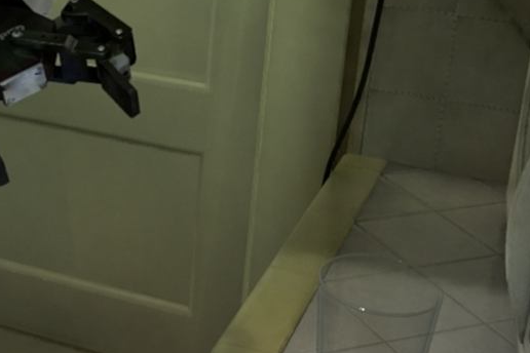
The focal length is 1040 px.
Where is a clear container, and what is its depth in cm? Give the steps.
Position in the image: (388, 327)
Endpoints: (317, 324), (435, 327)
Apparent span = sqrt((435 - 317)**2 + (327 - 324)**2) = 118 px
Physical span ~ 8.0 cm
Distance = focal length * physical span / apparent span = 1040 * 8.0 / 118 = 70.5 cm
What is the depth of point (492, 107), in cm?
125.4
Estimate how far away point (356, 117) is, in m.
1.320
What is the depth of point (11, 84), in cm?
65.1
